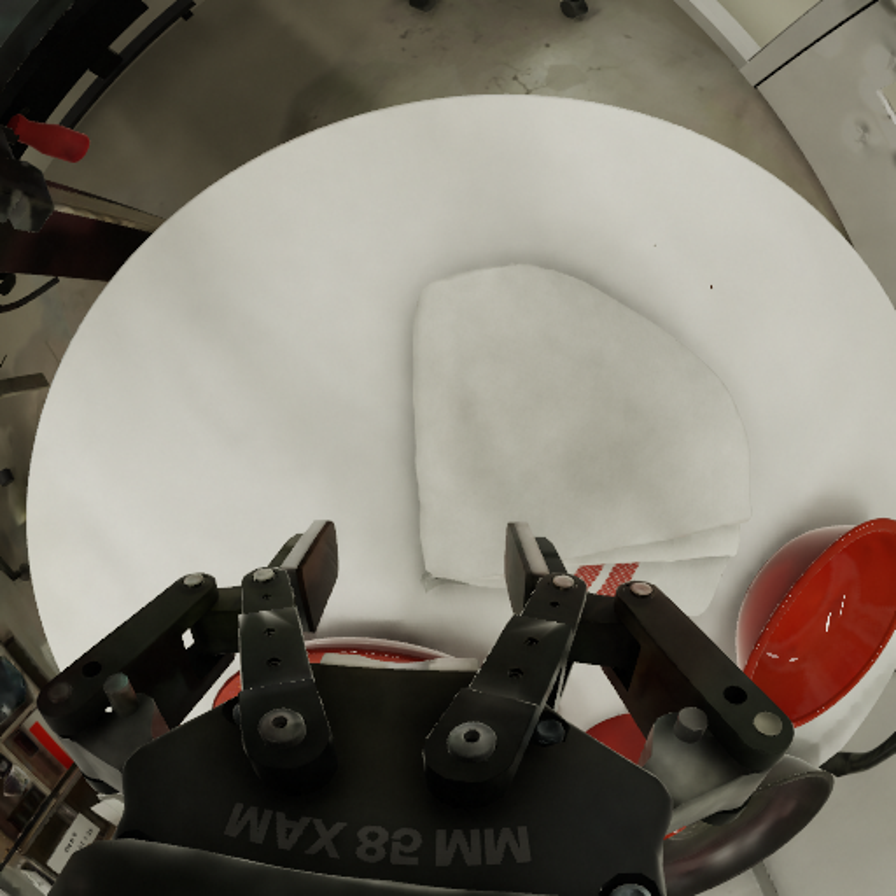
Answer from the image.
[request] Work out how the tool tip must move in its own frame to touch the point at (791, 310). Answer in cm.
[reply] 21.5 centimeters right, 10.0 centimeters up and 7.4 centimeters forward
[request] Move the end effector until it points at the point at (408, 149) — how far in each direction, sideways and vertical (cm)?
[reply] 1.0 centimeters left and 16.9 centimeters up
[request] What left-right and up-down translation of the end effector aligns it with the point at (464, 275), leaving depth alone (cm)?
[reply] 1.7 centimeters right and 9.6 centimeters up
